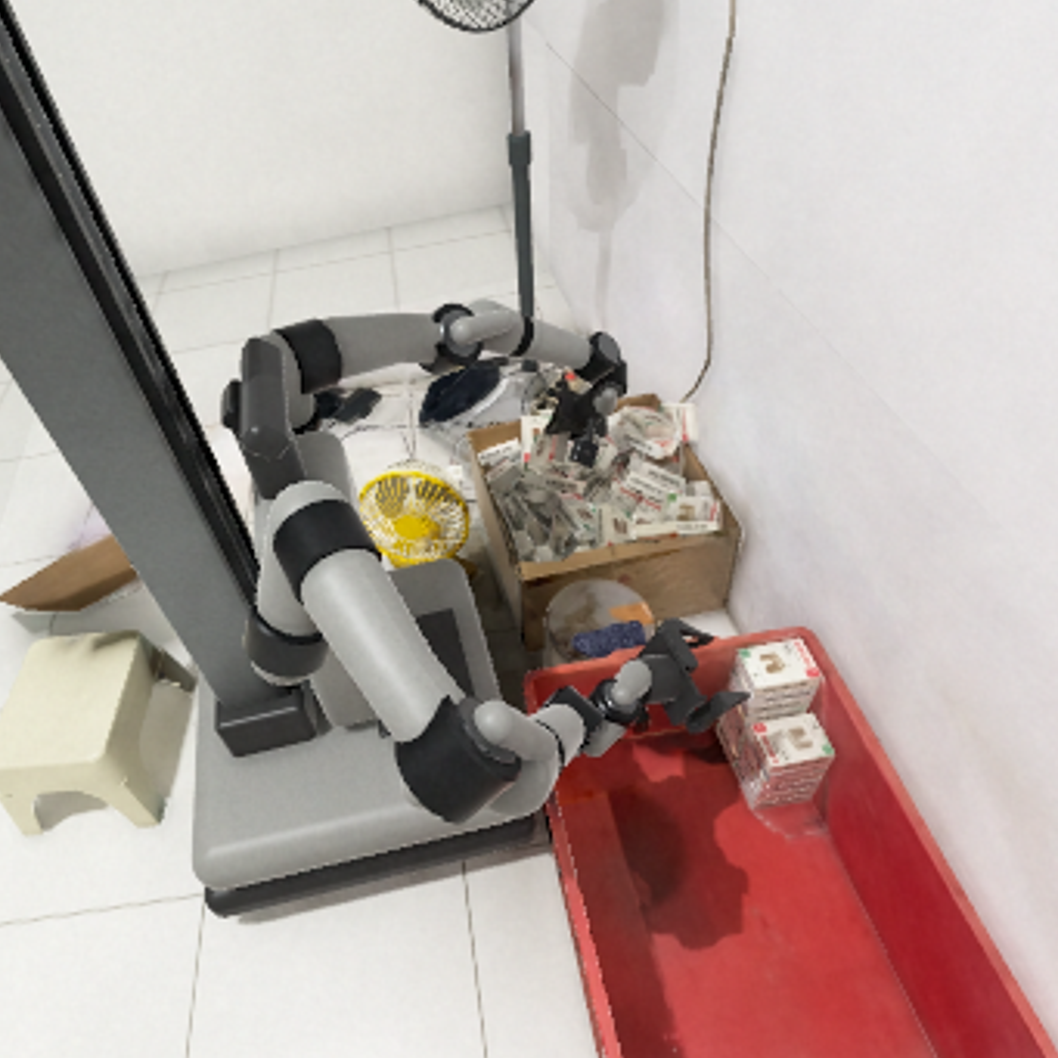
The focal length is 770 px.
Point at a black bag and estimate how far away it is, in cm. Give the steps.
Pixel: (463, 386)
Edge pixels: (418, 411), (499, 371)
Apparent span = √((499 − 418)² + (411 − 371)²) = 90 px
Real span ≈ 22.1 cm
Depth = focal length × real span ÷ apparent span = 770 × 22.1 ÷ 90 = 189.1 cm
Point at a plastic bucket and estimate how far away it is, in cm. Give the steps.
Pixel: (606, 600)
Edge pixels: (546, 628), (647, 607)
Apparent span = √((647 − 546)² + (628 − 607)²) = 103 px
Real span ≈ 16.3 cm
Depth = focal length × real span ÷ apparent span = 770 × 16.3 ÷ 103 = 121.9 cm
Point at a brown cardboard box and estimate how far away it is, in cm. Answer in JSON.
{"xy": [677, 581], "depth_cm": 133.5}
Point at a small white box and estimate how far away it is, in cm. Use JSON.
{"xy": [771, 736], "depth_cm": 107.7}
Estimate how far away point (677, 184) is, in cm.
129.0
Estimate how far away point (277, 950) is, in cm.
112.2
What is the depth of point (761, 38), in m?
0.946
